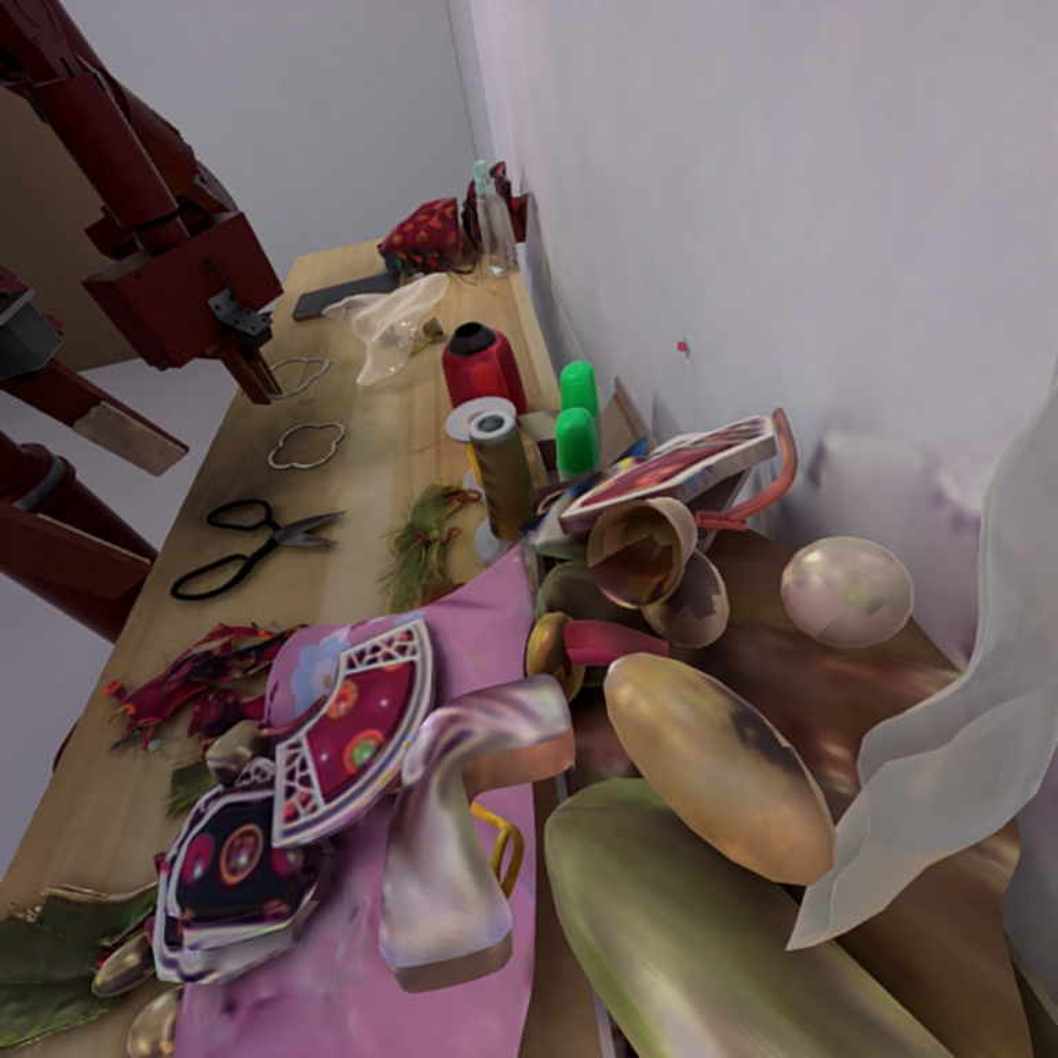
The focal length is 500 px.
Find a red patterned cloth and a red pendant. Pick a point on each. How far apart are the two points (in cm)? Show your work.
Red patterned cloth: at (423, 239), depth ≈ 76.6 cm
Red pendant: at (717, 464), depth ≈ 16.0 cm
Difference across the image ≈ 47.9 cm
Depth difference = 76.6 − 16.0 = 60.6 cm
Straight-line distance = √(difference across the image² + depth difference²) = √(47.9² + 60.6²) = 77.2 cm
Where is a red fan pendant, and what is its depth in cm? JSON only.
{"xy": [342, 787], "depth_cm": 21.2}
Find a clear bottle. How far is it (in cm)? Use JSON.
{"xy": [491, 233], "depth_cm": 71.7}
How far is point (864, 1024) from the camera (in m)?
0.10
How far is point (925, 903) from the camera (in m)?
0.11
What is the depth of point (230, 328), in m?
0.46
